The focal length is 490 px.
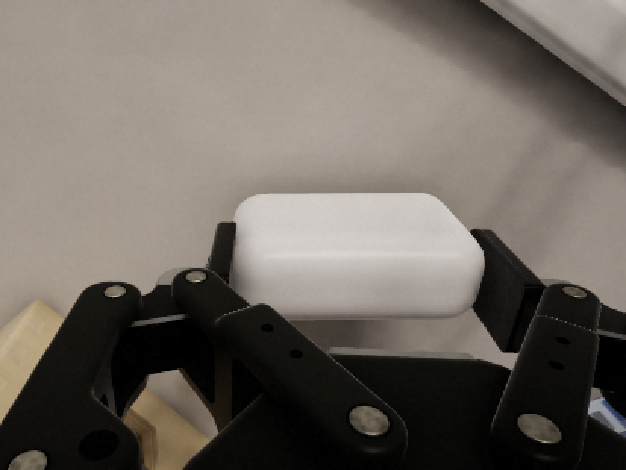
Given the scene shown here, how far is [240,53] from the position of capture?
0.573 feet

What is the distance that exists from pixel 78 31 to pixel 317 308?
0.12 metres

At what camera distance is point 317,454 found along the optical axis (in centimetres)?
7.6

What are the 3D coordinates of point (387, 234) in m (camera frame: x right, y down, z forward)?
(0.021, 0.000, 0.151)

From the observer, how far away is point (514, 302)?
0.14m

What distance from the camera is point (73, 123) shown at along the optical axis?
0.581 feet

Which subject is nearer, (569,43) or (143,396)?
(569,43)

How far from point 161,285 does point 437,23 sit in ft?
0.43

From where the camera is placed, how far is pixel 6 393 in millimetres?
163

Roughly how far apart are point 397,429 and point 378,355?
2.8 centimetres

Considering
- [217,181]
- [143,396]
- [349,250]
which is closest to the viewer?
[349,250]

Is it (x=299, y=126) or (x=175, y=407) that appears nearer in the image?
(x=299, y=126)

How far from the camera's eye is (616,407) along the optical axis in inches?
5.04

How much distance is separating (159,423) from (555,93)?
8.48 inches

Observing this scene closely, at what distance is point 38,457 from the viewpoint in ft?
0.22

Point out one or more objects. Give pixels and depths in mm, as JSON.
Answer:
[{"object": "white rounded block", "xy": [319, 234], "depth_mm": 148}]

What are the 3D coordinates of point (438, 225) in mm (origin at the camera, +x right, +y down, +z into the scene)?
(38, -3, 158)

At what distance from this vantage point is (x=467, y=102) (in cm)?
19.2
